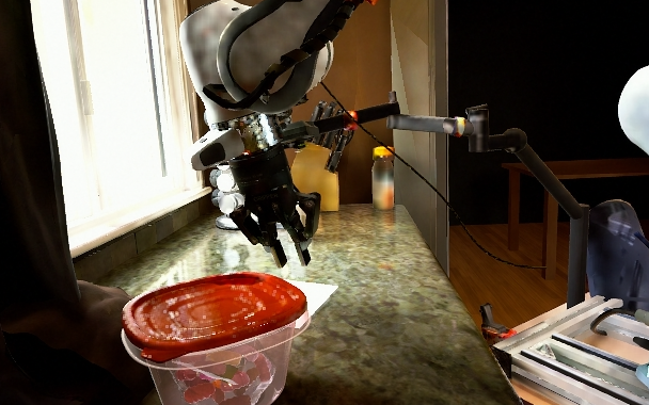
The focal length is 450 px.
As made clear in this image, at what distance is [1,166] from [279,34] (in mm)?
355

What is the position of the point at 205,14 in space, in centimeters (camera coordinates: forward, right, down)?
(50.2, -13.4, -21.3)

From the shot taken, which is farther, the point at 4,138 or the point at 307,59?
the point at 4,138

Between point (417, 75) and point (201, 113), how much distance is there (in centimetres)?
68.6

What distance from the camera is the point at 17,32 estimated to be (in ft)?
1.734

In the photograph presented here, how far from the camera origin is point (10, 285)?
0.489 m

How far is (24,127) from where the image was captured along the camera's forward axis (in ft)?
1.704

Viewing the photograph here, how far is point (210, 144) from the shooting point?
0.537 meters

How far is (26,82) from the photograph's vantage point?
528mm

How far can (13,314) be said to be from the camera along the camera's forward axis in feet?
1.539

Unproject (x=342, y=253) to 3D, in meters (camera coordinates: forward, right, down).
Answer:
(0.904, 0.036, 0.102)

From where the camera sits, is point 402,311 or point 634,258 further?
point 634,258

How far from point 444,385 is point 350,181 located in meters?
1.026

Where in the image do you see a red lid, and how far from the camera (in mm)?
[225, 297], 457 mm

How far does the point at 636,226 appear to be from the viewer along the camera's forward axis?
772mm

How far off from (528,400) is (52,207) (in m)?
0.649

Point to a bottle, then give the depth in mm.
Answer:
[381,199], 1311 mm

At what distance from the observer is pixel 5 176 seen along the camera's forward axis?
0.504 metres

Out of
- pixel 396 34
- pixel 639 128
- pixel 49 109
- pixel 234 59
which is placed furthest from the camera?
pixel 396 34
